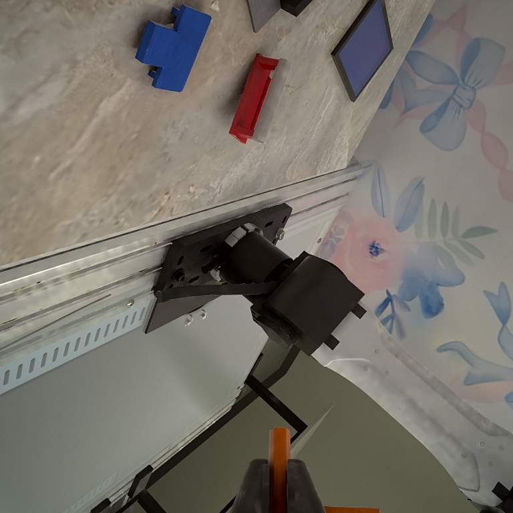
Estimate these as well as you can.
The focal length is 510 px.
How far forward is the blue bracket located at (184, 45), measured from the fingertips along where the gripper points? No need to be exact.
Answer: 10 inches
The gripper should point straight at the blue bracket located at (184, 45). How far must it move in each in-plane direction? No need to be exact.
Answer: Left: 2 inches; up: 2 inches
